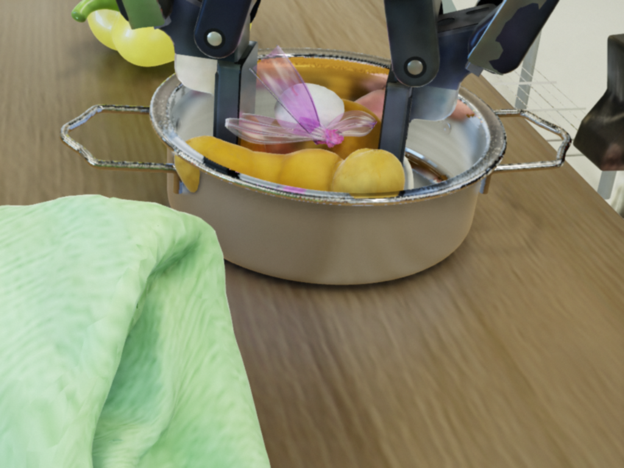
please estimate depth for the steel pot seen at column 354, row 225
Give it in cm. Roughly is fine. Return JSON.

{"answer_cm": 27}

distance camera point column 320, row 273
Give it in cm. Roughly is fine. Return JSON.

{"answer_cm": 27}

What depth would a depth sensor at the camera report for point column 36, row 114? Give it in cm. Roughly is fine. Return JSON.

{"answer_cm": 35}

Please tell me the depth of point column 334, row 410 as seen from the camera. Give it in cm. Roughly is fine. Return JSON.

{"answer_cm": 24}

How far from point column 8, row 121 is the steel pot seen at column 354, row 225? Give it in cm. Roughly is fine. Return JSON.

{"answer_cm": 14}

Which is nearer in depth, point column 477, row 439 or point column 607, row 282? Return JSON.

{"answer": "point column 477, row 439"}

